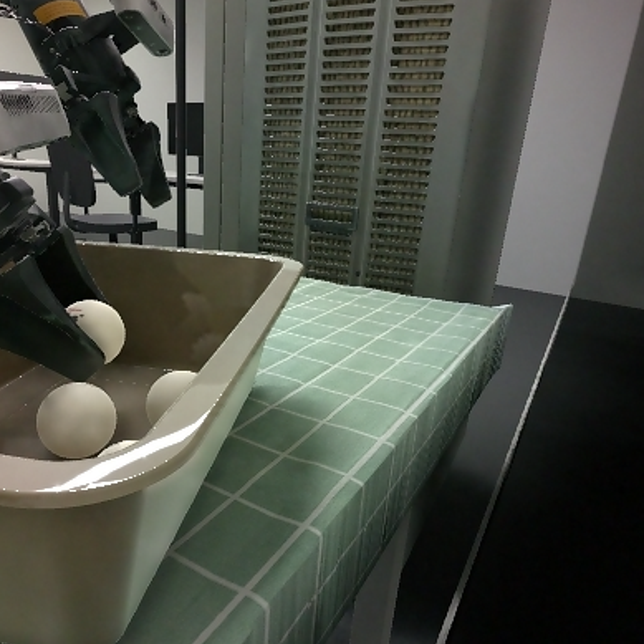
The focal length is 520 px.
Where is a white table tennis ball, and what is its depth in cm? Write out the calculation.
Pixel: (95, 326)
Opposite edges: (84, 301), (120, 350)
Apparent span = √((120 - 84)² + (350 - 301)²) = 61 px
Physical span ≈ 3.5 cm
Distance = focal length × physical span / apparent span = 520 × 3.5 / 61 = 29.8 cm
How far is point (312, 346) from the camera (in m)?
0.478
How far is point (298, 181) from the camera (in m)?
0.893
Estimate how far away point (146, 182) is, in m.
0.490
